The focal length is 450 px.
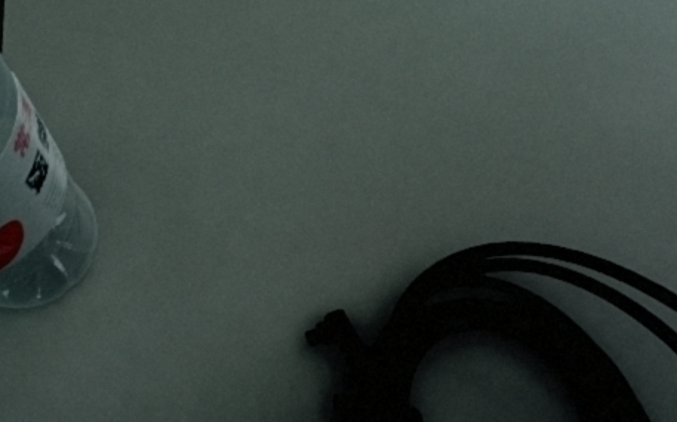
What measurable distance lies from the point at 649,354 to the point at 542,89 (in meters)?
0.13

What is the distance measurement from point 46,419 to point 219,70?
0.582ft

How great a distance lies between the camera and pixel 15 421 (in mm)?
156

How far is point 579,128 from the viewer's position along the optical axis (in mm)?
276

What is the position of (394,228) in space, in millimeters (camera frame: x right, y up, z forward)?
(18, -4, 227)

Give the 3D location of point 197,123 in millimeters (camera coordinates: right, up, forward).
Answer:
(-75, 46, 217)

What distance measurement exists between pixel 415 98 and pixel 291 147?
2.95 inches

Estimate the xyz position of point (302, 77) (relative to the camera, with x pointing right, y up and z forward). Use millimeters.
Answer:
(-24, 75, 244)

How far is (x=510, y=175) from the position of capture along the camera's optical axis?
25.4 centimetres

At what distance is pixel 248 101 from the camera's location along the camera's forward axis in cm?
22.9

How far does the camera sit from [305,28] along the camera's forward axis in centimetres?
25.6

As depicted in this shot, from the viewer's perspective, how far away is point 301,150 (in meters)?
0.23

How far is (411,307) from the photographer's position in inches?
7.43

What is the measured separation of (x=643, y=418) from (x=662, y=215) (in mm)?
98

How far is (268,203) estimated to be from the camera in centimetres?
21.3

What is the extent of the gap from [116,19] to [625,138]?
27.7 cm

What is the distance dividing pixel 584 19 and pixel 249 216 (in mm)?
237

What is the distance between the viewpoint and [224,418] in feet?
0.59
